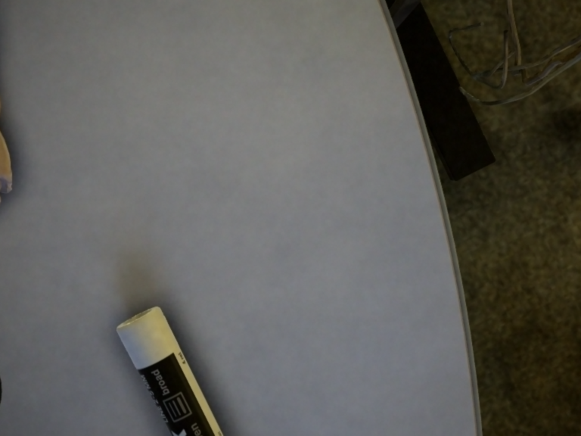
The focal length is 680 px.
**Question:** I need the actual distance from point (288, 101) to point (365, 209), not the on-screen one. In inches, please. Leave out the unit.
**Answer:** 2.0

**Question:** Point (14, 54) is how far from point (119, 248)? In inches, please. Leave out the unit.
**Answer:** 3.4

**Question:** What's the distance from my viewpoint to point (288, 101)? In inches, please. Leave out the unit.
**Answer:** 10.5

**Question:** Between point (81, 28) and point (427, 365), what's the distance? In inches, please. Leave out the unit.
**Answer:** 7.5

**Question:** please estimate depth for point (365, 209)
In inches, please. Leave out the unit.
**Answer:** 10.6

